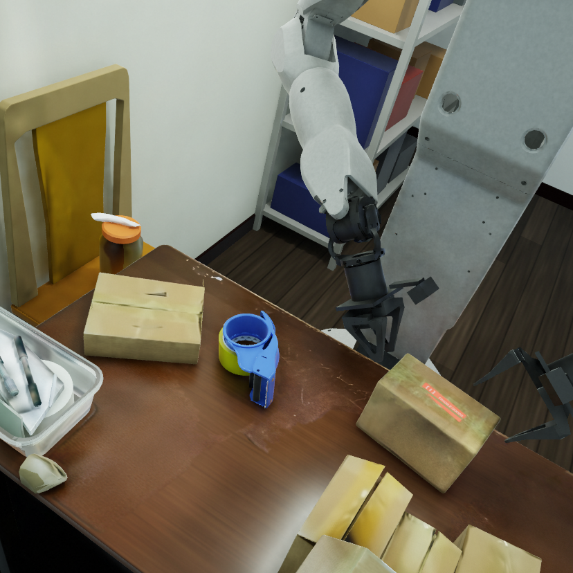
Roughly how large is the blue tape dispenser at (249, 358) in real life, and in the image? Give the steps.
Actual size ~ 15.5 cm
Opposite edges: (244, 313), (254, 401)
Size in the image = sqrt((254 - 244)**2 + (401 - 313)**2) = 89 px
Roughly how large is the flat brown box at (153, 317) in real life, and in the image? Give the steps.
Actual size ~ 18.7 cm
Opposite edges: (88, 313), (201, 321)
Size in the image = sqrt((201 - 88)**2 + (321 - 313)**2) = 113 px
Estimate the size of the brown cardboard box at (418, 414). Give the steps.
Actual size ~ 17.2 cm
Opposite edges: (377, 382), (473, 457)
Size in the image = sqrt((473 - 377)**2 + (457 - 382)**2) = 122 px
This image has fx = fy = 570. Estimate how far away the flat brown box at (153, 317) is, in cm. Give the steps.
Depth = focal length * actual size / size in the image = 570 * 18.7 / 113 = 94.3 cm
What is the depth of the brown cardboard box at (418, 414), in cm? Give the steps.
Depth = focal length * actual size / size in the image = 570 * 17.2 / 122 = 80.4 cm
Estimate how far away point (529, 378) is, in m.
2.259
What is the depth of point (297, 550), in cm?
67.5
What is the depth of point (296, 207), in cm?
248.0
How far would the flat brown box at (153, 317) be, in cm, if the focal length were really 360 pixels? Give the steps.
Depth = focal length * actual size / size in the image = 360 * 18.7 / 113 = 59.6 cm
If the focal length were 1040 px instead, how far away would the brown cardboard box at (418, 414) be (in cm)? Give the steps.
Depth = focal length * actual size / size in the image = 1040 * 17.2 / 122 = 146.6 cm
